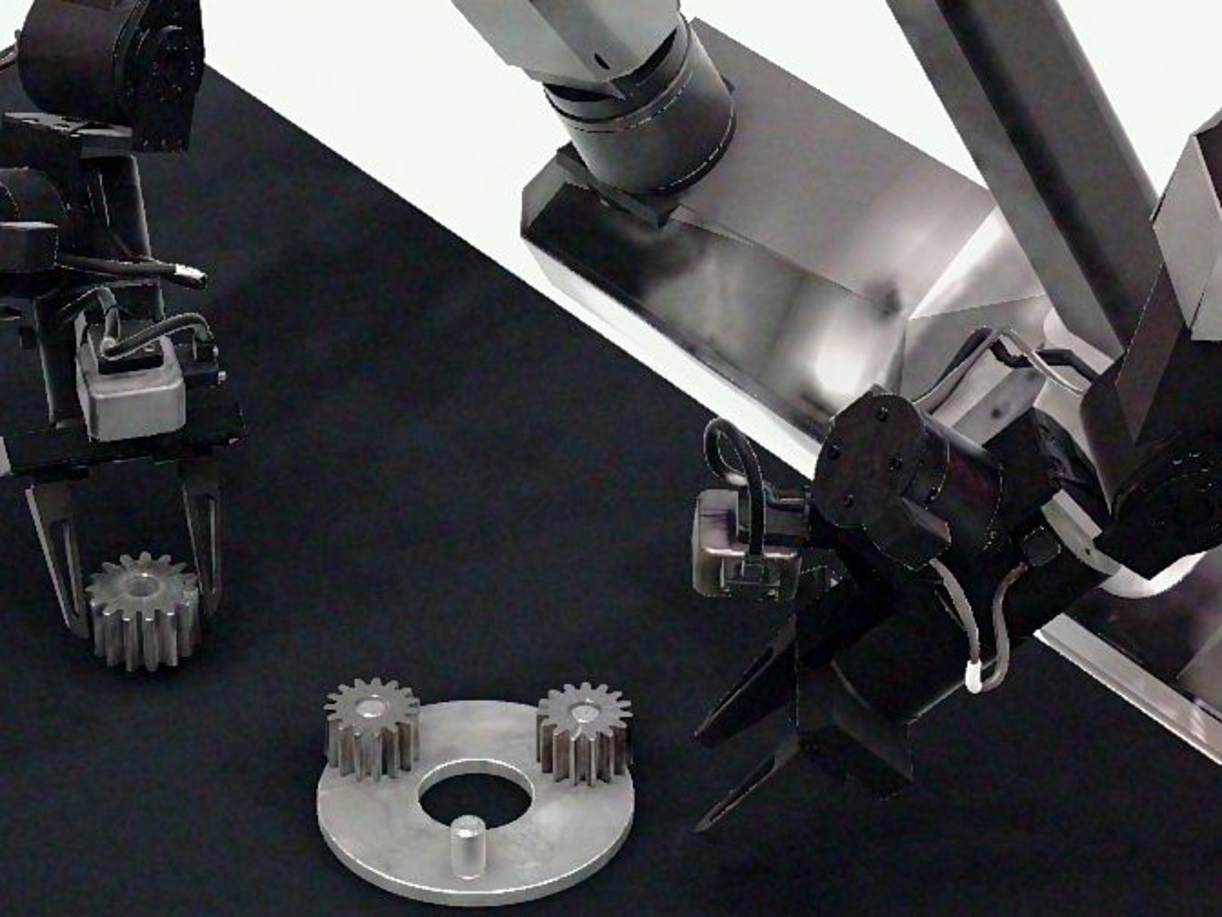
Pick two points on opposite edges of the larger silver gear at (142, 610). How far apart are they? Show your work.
Actual size ≈ 5.0 cm
Opposite edges: (139, 560), (146, 667)
Apparent size = √((146 − 139)² + (667 − 560)²) = 107 px
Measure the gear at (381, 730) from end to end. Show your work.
Actual size ≈ 4.2 cm
Opposite edges: (323, 730), (420, 730)
Apparent size = 420 − 323 = 97 px
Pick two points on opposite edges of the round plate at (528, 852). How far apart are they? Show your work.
Actual size ≈ 13.6 cm
Opposite edges: (318, 803), (634, 803)
Apparent size = 634 − 318 = 316 px
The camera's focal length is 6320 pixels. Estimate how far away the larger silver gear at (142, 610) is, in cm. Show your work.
Distance = focal length × actual size ÷ apparent size = 6320 × 5.0 ÷ 107 = 295.3 cm
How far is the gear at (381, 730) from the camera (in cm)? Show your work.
Distance = focal length × actual size ÷ apparent size = 6320 × 4.2 ÷ 97 = 273.6 cm
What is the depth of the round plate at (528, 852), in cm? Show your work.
Distance = focal length × actual size ÷ apparent size = 6320 × 13.6 ÷ 316 = 272.0 cm
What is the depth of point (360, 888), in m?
2.695
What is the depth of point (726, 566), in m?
2.548
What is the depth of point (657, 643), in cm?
283.5
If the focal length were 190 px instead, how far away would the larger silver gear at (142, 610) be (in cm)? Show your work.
Distance = focal length × actual size ÷ apparent size = 190 × 5.0 ÷ 107 = 8.9 cm
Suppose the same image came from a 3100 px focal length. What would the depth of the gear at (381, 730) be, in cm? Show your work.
Distance = focal length × actual size ÷ apparent size = 3100 × 4.2 ÷ 97 = 134.2 cm
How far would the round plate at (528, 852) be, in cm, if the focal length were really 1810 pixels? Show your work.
Distance = focal length × actual size ÷ apparent size = 1810 × 13.6 ÷ 316 = 77.9 cm
